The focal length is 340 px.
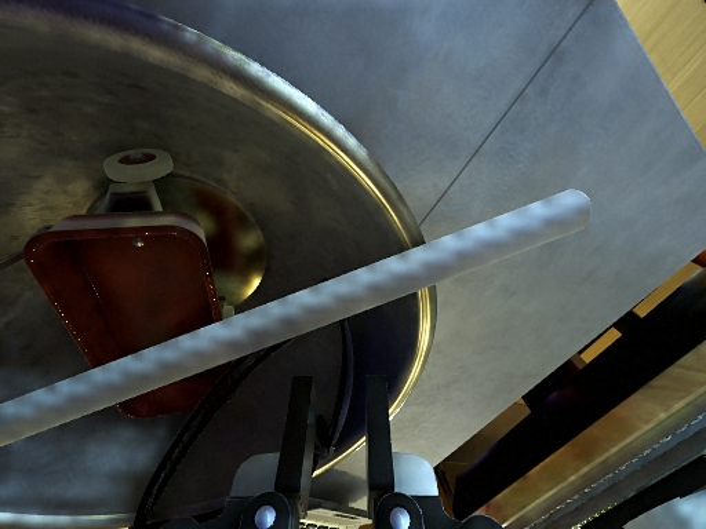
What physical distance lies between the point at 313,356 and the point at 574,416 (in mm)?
445

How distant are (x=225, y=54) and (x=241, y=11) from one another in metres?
0.077

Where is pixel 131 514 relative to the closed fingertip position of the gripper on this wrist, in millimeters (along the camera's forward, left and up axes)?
(24, 93, -64)

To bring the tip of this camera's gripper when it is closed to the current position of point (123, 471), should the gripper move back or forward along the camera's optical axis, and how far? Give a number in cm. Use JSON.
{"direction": "forward", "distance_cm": 3.3}

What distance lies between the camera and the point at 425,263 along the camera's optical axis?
0.088 meters

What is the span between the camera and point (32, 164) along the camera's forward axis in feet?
0.387

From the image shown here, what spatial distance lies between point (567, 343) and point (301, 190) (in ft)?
0.892

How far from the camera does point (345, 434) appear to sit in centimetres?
15.4

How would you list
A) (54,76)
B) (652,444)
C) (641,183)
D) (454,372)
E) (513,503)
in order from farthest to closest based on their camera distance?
1. (513,503)
2. (652,444)
3. (454,372)
4. (641,183)
5. (54,76)

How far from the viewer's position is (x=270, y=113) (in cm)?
6.9

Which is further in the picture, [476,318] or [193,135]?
[476,318]

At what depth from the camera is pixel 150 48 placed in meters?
0.058

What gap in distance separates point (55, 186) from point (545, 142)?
21.9cm

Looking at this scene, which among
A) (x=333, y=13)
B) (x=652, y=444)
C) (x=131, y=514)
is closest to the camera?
(x=333, y=13)

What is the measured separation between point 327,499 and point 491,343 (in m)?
0.254

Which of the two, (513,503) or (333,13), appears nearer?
(333,13)

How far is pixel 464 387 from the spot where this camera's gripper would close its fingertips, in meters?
0.204

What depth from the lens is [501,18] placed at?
0.444ft

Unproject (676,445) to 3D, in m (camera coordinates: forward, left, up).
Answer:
(0.363, -0.350, -0.196)

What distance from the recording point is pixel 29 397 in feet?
0.301

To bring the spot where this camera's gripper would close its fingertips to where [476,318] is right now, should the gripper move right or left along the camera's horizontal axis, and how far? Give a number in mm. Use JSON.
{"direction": "right", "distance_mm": 94}

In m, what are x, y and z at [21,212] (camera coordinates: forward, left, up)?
(0.128, 0.127, 0.020)

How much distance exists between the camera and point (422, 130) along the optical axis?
15.4 cm

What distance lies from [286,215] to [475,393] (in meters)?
0.245

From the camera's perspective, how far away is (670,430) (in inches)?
14.58

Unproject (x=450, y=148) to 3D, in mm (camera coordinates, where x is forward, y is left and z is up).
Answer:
(162, -47, 56)

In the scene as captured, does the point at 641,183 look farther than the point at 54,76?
Yes
